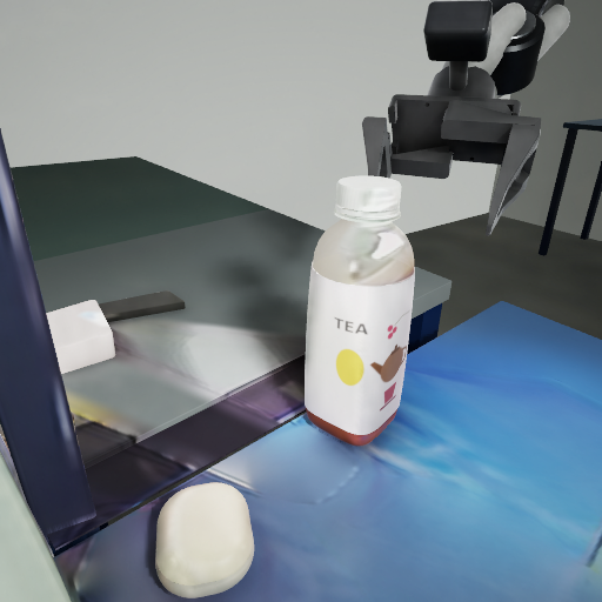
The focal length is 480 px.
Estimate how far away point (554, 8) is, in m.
0.43
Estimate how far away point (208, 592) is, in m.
0.23
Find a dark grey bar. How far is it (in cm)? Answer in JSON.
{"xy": [154, 302], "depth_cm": 52.1}
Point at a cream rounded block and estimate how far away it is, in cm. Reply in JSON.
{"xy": [208, 549], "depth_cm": 23.8}
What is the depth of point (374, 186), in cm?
27.6
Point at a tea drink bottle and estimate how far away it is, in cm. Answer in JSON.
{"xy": [336, 392], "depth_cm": 32.1}
